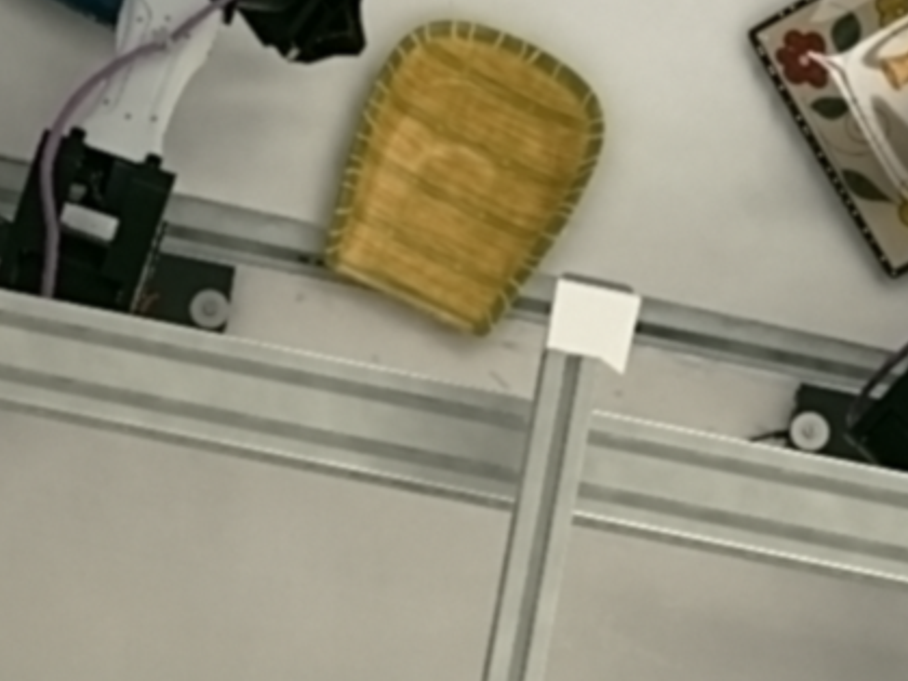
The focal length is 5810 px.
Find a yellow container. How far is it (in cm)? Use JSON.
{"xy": [465, 174], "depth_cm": 419.0}
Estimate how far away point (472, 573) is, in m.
4.123
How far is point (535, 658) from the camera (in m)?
3.083
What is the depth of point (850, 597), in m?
4.151
